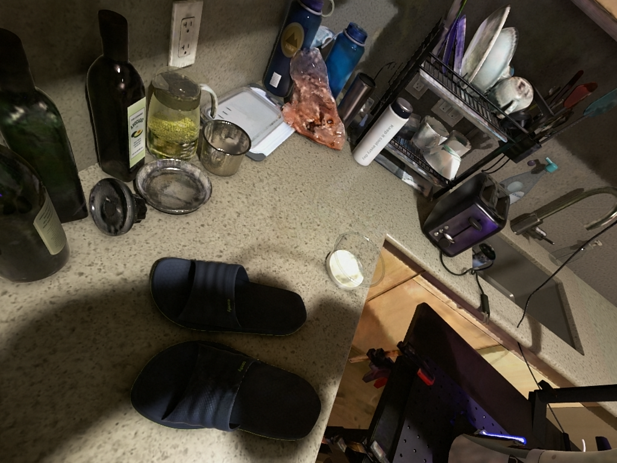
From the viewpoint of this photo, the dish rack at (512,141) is 80.2 cm away.
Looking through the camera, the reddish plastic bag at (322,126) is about 84.5 cm away.
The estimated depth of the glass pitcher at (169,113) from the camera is 48.3 cm.
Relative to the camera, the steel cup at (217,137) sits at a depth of 63.2 cm.
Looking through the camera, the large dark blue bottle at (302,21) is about 72.9 cm away.
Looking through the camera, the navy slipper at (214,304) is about 41.8 cm away.
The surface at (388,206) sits 87.1 cm from the camera.
